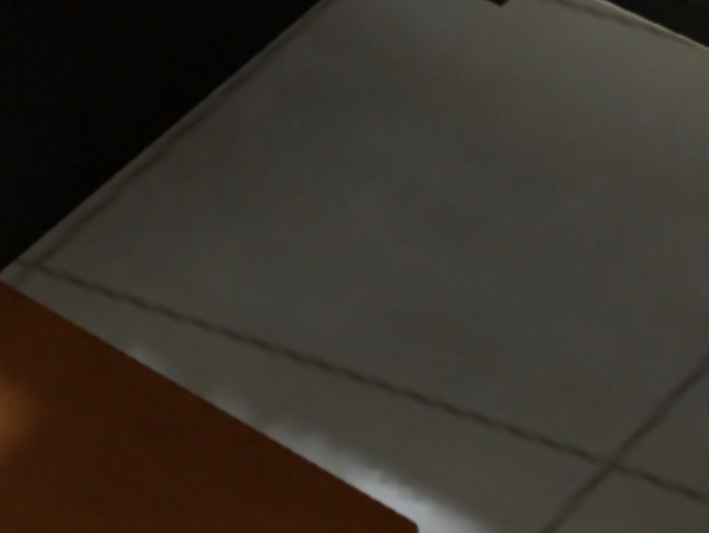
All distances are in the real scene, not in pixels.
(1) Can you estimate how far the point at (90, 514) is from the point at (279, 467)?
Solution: 12 centimetres.
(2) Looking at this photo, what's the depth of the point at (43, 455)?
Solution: 336 centimetres.
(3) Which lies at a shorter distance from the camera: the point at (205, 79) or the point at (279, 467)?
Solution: The point at (279, 467).
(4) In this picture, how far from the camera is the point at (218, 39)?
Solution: 410 centimetres.
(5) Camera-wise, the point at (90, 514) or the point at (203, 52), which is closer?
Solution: The point at (90, 514).
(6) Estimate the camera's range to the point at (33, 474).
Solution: 335 centimetres.
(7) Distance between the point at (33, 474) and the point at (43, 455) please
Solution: 2 centimetres.
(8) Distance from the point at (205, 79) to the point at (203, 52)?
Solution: 3 centimetres.
